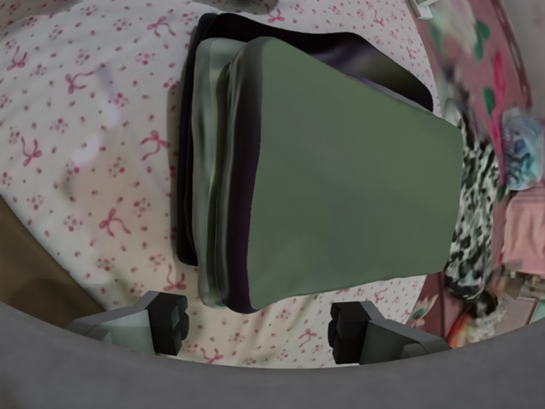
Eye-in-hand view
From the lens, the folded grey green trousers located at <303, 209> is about sixteen centimetres away.
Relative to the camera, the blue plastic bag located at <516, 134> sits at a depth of sixty-seven centimetres.
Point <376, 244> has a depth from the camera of nineteen centimetres.
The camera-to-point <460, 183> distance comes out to twenty-four centimetres.
